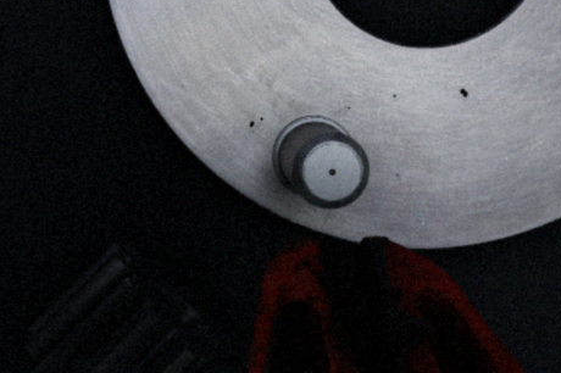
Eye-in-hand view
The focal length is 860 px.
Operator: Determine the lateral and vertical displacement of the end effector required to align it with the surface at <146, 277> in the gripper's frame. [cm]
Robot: You'd move 2.5cm left and 4.6cm down.
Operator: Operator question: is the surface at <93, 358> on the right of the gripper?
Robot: No.
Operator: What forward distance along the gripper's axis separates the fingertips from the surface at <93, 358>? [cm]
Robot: 4.4cm forward.
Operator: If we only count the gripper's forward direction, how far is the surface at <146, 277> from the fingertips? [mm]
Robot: I'd say 59mm.
